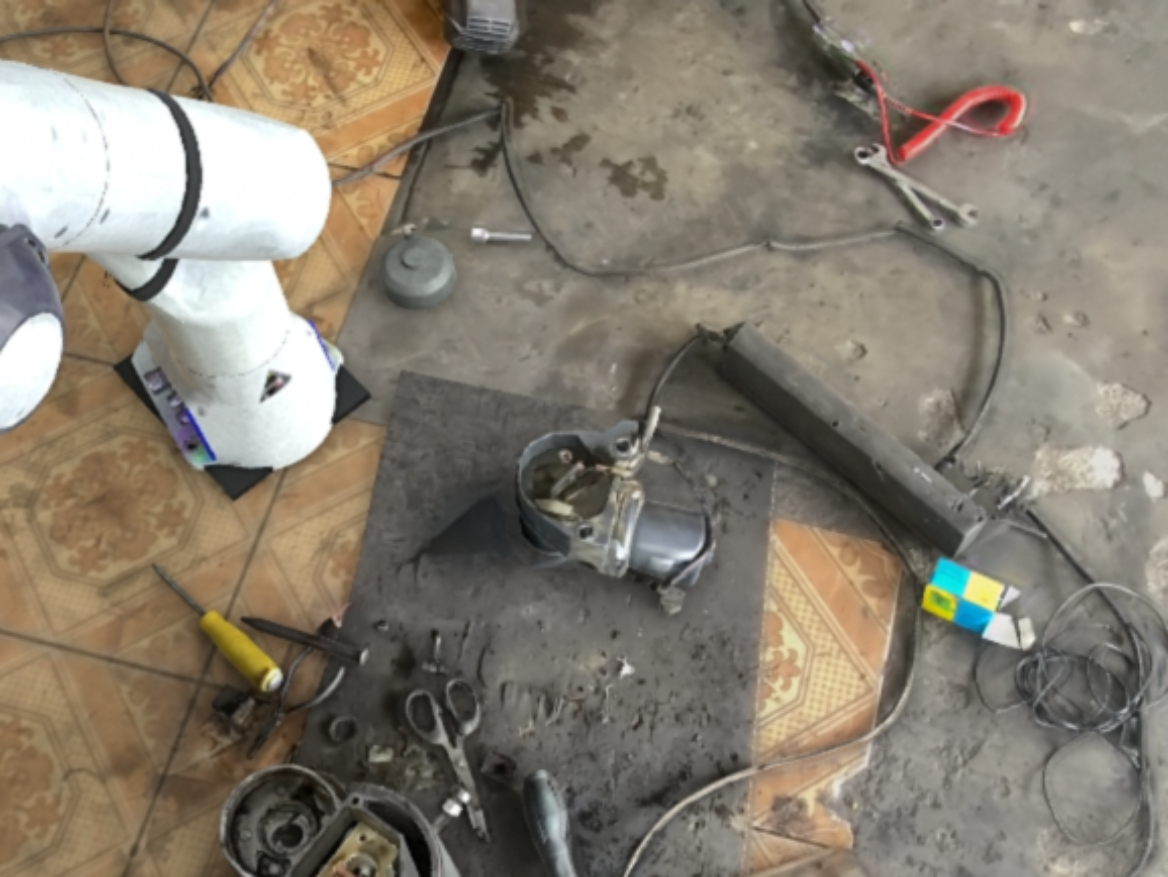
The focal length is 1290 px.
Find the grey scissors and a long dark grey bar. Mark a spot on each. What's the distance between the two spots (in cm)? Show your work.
Grey scissors: at (469, 787), depth ≈ 110.7 cm
Long dark grey bar: at (938, 518), depth ≈ 116.1 cm
Gap across the image ≈ 47.9 cm
Depth gap = 116.1 − 110.7 = 5.4 cm
Distance = √(gap across the image² + depth gap²) = √(47.9² + 5.4²) = 48.2 cm
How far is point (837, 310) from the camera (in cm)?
131.0
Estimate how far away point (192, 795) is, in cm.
112.6
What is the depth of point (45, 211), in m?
0.74
